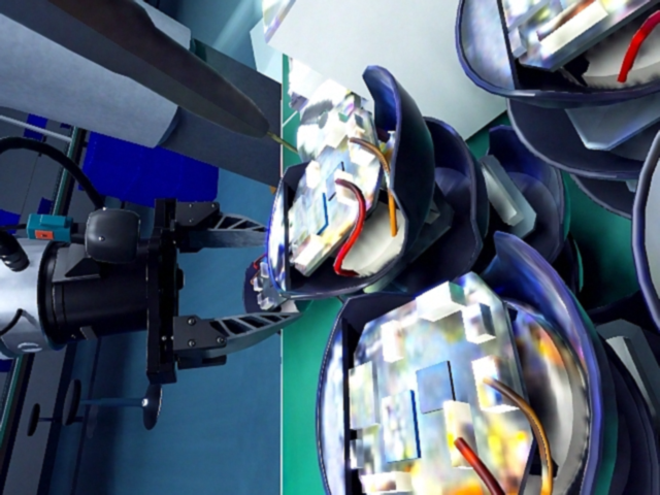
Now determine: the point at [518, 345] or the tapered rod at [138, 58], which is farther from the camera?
The tapered rod at [138, 58].
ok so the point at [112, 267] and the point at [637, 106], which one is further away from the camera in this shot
The point at [112, 267].
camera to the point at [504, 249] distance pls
Approx. 9.8 cm.
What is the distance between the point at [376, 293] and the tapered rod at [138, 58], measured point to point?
Approx. 17.4 cm.
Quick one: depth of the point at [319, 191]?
Approx. 15.7 cm.
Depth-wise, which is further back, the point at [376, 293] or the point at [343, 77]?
The point at [343, 77].
